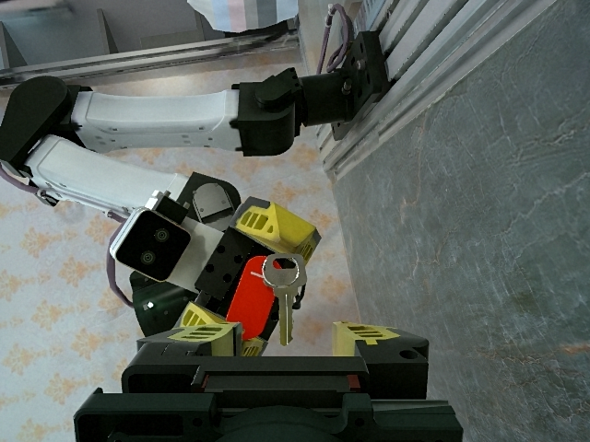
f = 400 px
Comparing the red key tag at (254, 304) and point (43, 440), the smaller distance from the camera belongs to the red key tag at (254, 304).
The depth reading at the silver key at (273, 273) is 8.8 in.
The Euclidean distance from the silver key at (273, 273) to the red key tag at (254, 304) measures 0.8 in.
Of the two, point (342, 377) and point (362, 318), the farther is point (362, 318).
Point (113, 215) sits 17.0 in from the camera.
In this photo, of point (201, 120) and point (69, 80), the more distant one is point (69, 80).
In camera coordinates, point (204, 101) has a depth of 18.8 in.
